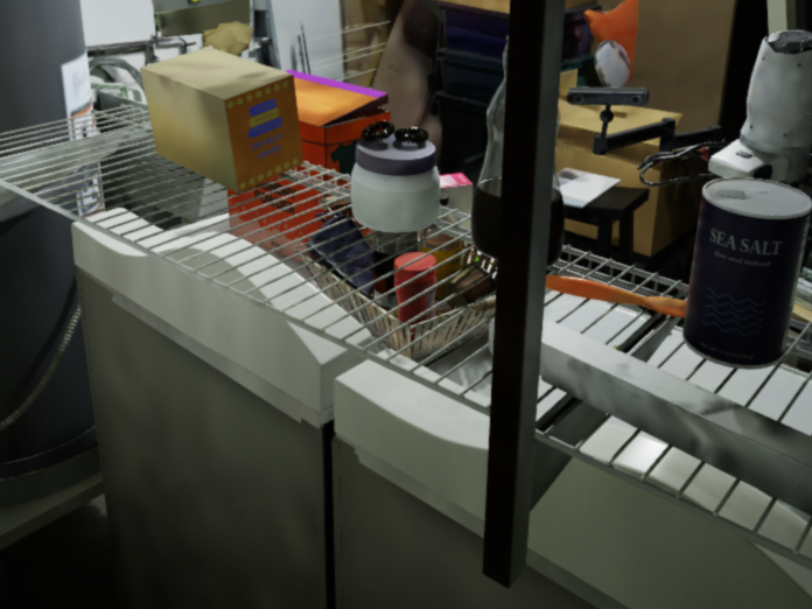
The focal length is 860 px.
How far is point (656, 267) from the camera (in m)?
2.96
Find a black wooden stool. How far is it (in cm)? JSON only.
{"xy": [606, 216], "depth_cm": 252.9}
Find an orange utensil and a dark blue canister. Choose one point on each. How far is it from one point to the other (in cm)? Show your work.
Orange utensil: pixel (558, 281), depth ≈ 82.2 cm
Dark blue canister: pixel (767, 216), depth ≈ 65.9 cm
Difference across the image ≈ 15.5 cm
Depth difference = 82.2 − 65.9 = 16.3 cm
Total distance = √(difference across the image² + depth difference²) = √(15.5² + 16.3²) = 22.5 cm
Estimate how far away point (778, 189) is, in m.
0.72
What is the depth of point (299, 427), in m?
1.19
